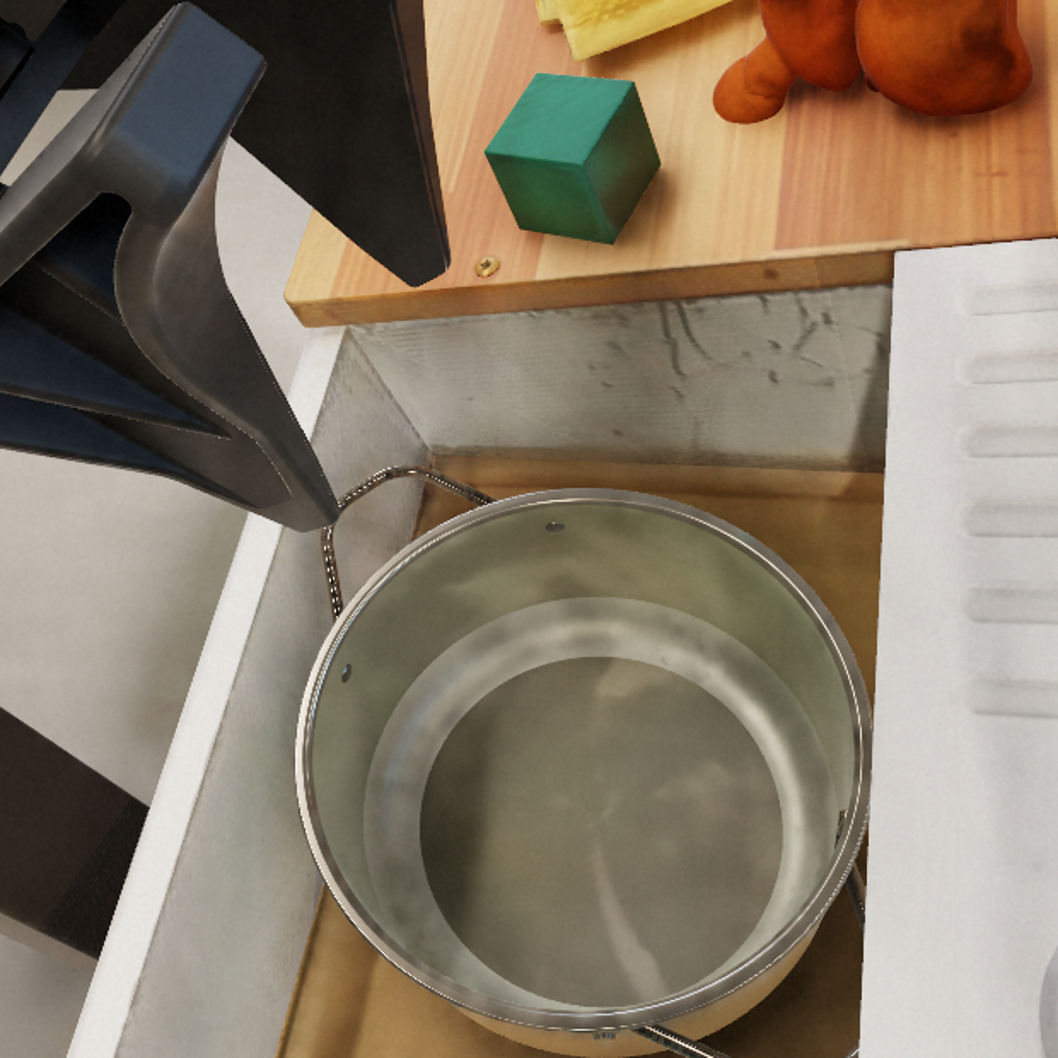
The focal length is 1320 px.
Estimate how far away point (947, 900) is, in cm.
22.1
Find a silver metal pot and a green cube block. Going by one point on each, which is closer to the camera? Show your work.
Silver metal pot: pixel (502, 720), depth ≈ 37.1 cm
Green cube block: pixel (546, 142), depth ≈ 32.4 cm
Comparison: 32.4 < 37.1
Closer to the camera: green cube block
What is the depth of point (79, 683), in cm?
109.4
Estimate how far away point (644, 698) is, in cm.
36.6
